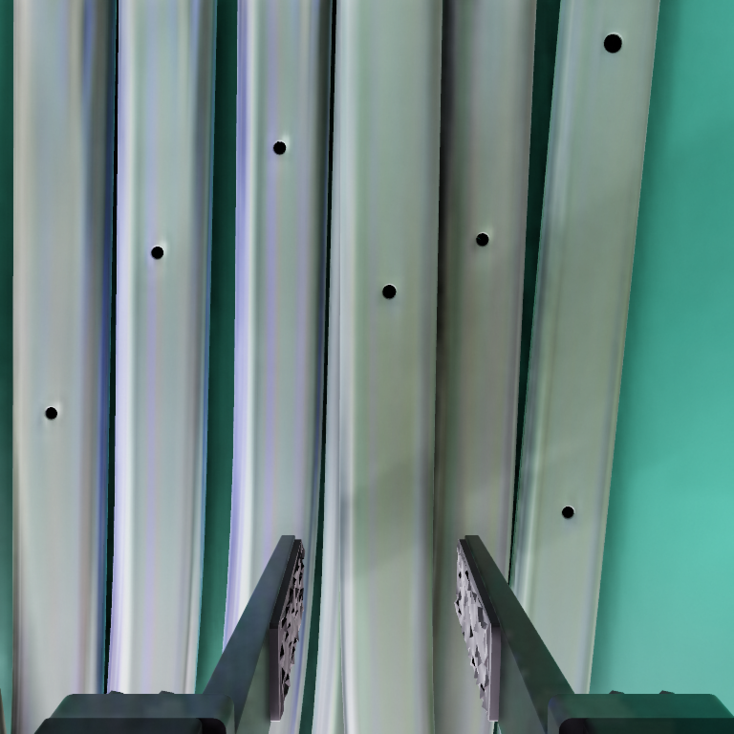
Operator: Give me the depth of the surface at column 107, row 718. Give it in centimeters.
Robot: It's about 9.8 cm away.
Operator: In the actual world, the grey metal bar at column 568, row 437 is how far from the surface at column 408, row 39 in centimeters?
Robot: Just about 12.5 cm.
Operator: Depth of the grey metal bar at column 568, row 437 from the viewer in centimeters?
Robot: It's about 20.8 cm away.
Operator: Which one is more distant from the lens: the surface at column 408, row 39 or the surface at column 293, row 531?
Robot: That would be the surface at column 293, row 531.
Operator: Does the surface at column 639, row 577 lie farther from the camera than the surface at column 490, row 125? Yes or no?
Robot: yes
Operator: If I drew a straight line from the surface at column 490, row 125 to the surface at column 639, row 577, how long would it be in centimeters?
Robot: Around 15.8 cm, point to point.
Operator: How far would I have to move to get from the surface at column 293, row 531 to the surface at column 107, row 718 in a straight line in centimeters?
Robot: Best guess: 11.4 cm.
